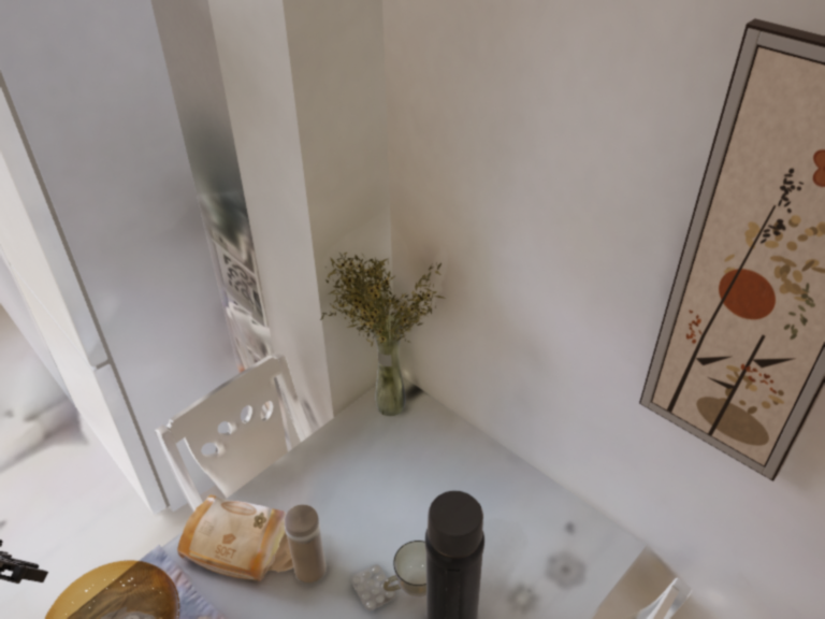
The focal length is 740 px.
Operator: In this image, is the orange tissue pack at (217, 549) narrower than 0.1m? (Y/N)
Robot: N
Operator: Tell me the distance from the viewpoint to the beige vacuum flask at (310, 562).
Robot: 1.6m
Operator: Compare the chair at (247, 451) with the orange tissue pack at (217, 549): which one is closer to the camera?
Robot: The orange tissue pack
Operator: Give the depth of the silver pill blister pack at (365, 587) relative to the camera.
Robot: 1.6m
